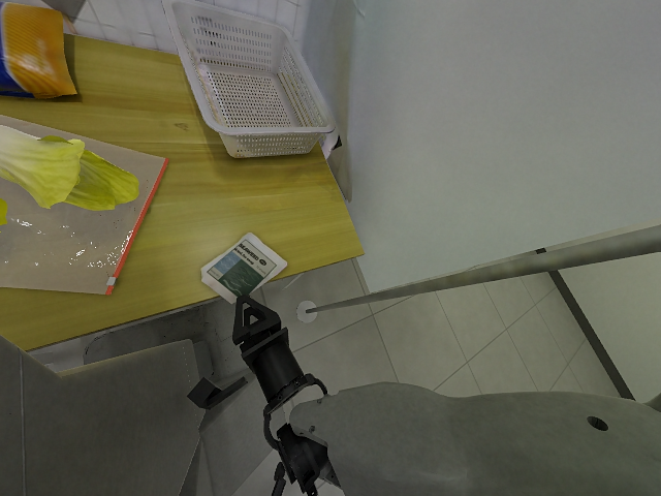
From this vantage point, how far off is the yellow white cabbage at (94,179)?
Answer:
The camera is 31.7 cm from the yellow white cabbage at (94,179).
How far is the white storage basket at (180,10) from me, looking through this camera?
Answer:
Estimated at 41.3 cm.
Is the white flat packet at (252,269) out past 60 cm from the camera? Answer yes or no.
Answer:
No.
